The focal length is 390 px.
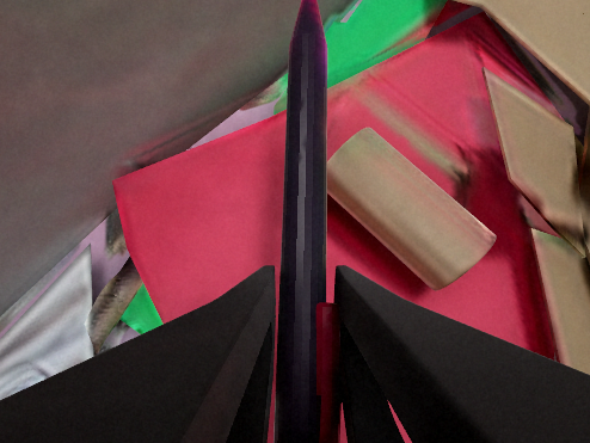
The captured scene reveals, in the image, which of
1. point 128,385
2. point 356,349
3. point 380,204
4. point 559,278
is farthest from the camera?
point 559,278

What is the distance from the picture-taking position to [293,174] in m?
0.10

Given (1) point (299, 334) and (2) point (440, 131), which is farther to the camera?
(2) point (440, 131)

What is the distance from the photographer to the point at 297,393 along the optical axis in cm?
8.1

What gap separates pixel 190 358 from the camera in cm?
3.9

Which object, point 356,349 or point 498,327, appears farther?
point 498,327

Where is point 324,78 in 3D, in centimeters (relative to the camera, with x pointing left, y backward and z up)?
(-0.8, -10.6, 4.0)

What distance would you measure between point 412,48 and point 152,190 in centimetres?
16.2

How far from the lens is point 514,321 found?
7.06 inches

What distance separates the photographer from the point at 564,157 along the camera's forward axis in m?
0.20

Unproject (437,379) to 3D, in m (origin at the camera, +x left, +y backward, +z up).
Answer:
(-0.013, -0.035, -0.014)

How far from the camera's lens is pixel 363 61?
8.63 inches

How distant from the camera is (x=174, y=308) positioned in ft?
0.55

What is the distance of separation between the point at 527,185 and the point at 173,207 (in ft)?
0.53

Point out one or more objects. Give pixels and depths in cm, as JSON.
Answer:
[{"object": "black writing implement", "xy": [308, 80], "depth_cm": 10.3}, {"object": "small cardboard roll", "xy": [437, 221], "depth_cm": 14.9}]

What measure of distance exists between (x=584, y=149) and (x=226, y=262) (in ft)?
0.65

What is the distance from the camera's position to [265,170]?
0.608 ft

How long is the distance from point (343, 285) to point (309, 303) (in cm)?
1.1
